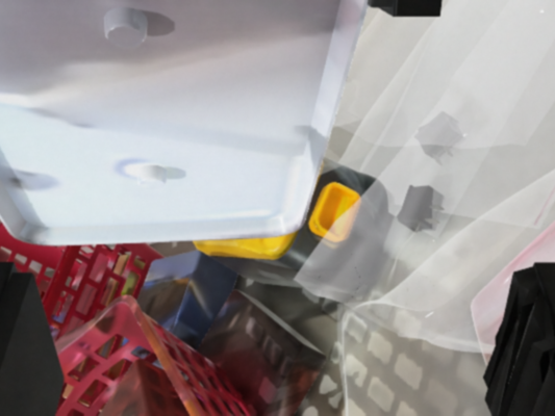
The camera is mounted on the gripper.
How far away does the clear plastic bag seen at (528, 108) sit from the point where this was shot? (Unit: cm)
That's 29.8 cm.
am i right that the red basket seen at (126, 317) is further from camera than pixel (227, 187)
Yes
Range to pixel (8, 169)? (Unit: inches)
Looks like 6.1 in.
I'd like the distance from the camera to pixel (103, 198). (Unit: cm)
About 17.1 cm from the camera.
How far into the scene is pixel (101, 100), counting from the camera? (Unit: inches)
Approximately 5.3 in.
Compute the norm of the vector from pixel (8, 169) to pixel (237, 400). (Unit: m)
About 0.246 m.
